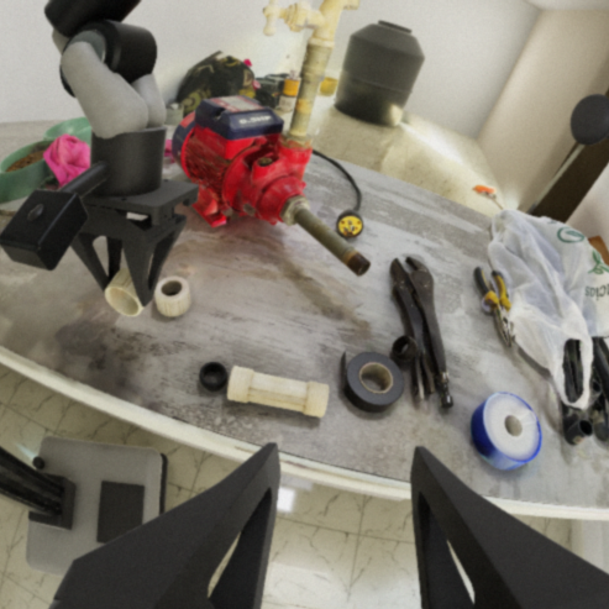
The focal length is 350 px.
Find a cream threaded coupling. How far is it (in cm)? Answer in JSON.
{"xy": [266, 387], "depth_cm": 29.6}
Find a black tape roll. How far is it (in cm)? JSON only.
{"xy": [368, 399], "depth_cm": 32.7}
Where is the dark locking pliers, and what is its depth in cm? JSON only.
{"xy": [410, 297], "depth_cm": 43.1}
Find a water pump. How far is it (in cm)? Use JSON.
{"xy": [257, 169], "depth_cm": 35.2}
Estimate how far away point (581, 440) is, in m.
0.355
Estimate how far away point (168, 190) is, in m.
0.212
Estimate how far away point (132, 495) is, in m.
0.880
